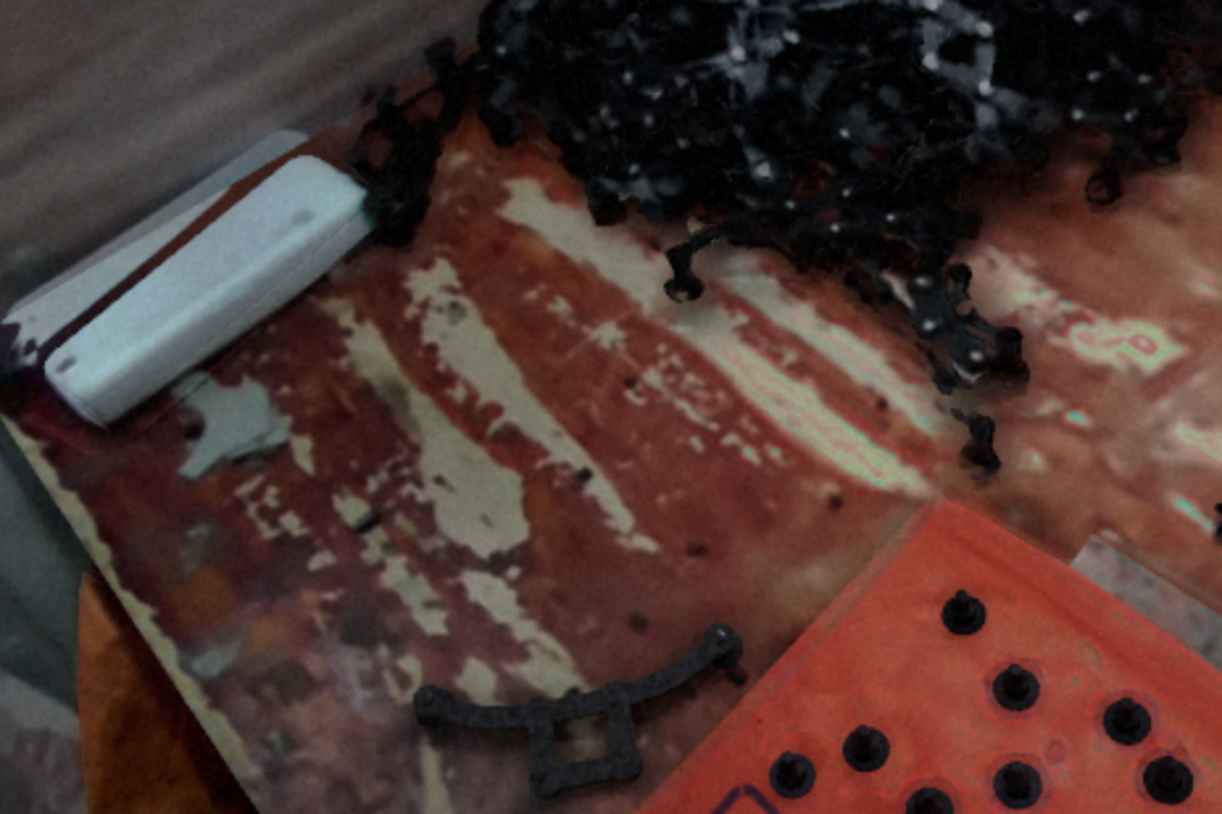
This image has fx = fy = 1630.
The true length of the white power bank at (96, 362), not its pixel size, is 0.150 m.
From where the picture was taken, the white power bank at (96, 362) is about 0.662 m away.
